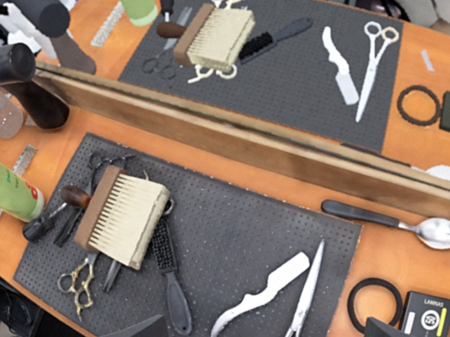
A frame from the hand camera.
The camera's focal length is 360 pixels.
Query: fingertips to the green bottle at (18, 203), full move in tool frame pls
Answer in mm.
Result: 336 mm to the left; 28 mm down; 238 mm forward.
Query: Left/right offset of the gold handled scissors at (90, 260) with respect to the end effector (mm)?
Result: 231 mm to the left.
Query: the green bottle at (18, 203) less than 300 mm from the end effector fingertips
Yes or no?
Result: No.
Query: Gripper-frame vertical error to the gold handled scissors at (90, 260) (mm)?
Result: 98 mm down.
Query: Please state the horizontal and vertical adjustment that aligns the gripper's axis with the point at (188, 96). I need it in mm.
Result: 94 mm to the left; 101 mm up.
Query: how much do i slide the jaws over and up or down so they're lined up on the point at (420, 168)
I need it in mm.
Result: 156 mm to the right; 27 mm up.
